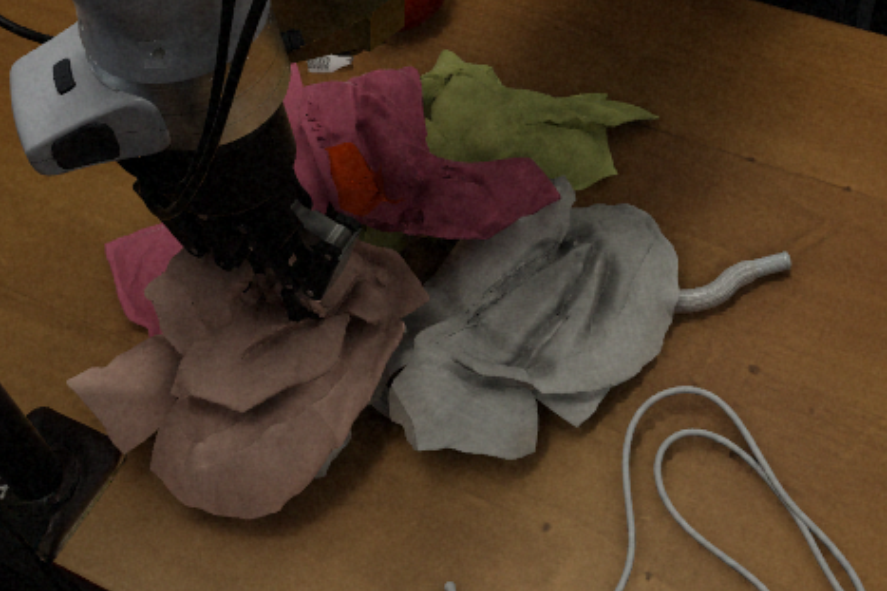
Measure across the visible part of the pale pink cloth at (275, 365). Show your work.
Real span ≈ 14.4 cm
Endpoints: (164, 271), (349, 427)
Span in pixels = √((349 − 164)² + (427 − 271)²) = 242 px
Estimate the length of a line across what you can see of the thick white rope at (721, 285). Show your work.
Real span ≈ 8.0 cm
Endpoints: (674, 309), (788, 254)
Span in pixels = √((788 − 674)² + (309 − 254)²) = 127 px
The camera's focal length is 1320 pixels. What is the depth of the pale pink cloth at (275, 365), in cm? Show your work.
Distance = focal length × real span ÷ span in pixels = 1320 × 14.4 ÷ 242 = 78.5 cm
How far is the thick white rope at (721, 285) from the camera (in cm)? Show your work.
Distance = focal length × real span ÷ span in pixels = 1320 × 8.0 ÷ 127 = 83.1 cm
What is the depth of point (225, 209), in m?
0.66
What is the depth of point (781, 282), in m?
0.83
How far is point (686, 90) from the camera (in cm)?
92.2
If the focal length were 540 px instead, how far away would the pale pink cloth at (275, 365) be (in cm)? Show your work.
Distance = focal length × real span ÷ span in pixels = 540 × 14.4 ÷ 242 = 32.1 cm
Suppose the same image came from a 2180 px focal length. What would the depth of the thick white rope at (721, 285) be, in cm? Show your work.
Distance = focal length × real span ÷ span in pixels = 2180 × 8.0 ÷ 127 = 137.3 cm
